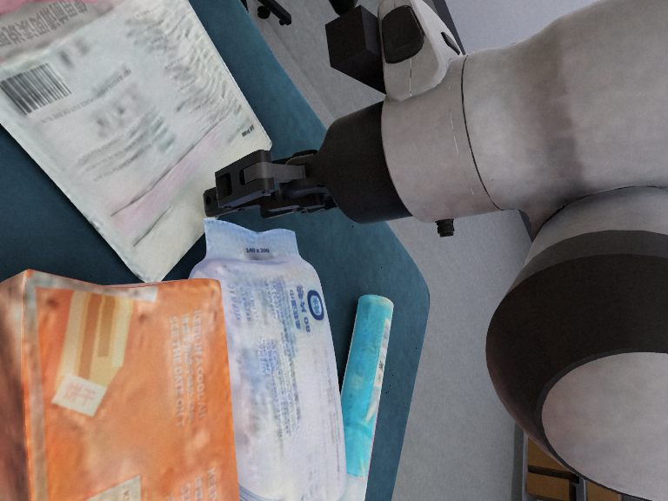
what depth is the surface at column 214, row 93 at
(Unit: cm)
36 cm.
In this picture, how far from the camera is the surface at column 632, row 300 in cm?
13 cm.
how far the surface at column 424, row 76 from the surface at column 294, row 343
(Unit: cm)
21 cm.
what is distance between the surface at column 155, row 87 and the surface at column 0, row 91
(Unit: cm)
10 cm.
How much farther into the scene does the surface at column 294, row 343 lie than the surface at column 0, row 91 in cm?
8 cm.
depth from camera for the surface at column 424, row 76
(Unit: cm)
22 cm.
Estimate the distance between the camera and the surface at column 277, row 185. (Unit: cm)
45 cm.
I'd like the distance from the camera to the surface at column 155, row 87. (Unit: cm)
31 cm.
